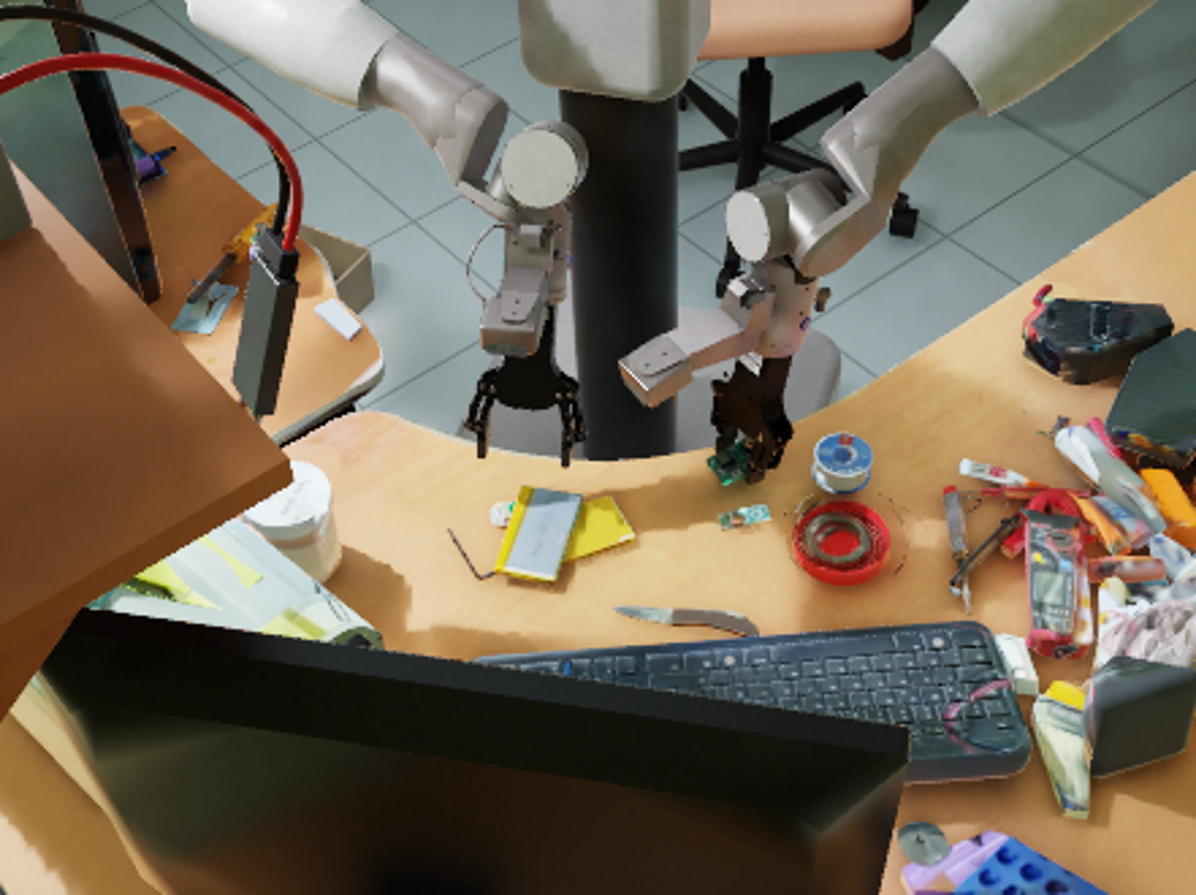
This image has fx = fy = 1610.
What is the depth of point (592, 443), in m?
2.11
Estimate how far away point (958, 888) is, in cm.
119.2
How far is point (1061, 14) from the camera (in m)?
1.23
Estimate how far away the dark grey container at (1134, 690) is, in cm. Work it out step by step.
Actual size ≈ 9.1 cm
Opposite edges: (1127, 769), (1149, 659)
Size in the image = √((1149 - 1127)² + (769 - 659)²) = 112 px
Depth = focal length · actual size / size in the image = 1610 · 9.1 / 112 = 130.8 cm
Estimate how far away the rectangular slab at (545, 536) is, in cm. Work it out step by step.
Actual size ≈ 6.1 cm
Opposite edges: (507, 523), (569, 544)
Size in the image = √((569 - 507)² + (544 - 523)²) = 65 px
Depth = focal length · actual size / size in the image = 1610 · 6.1 / 65 = 151.1 cm
